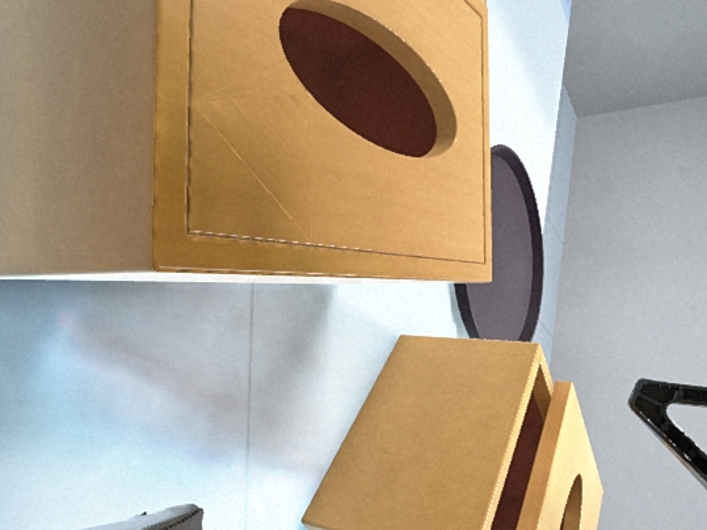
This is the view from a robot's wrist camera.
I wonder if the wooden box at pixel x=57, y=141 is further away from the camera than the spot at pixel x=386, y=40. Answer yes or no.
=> no
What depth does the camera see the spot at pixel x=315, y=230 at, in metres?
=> Around 0.141 metres.
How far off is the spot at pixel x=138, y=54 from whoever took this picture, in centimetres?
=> Estimated at 10.9 centimetres.
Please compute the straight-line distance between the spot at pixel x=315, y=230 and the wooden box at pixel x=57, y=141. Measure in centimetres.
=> That's roughly 6.0 centimetres.
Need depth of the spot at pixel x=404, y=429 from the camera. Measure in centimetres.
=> Roughly 27.2 centimetres.
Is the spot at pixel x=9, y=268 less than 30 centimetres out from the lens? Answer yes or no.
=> yes
